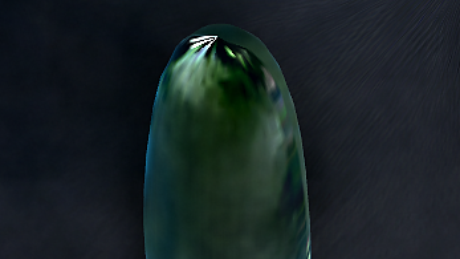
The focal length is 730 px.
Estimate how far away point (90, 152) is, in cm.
12.7
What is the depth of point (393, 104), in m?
0.123
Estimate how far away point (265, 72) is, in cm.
9.0
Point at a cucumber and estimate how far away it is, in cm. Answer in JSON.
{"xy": [226, 144], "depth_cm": 8.9}
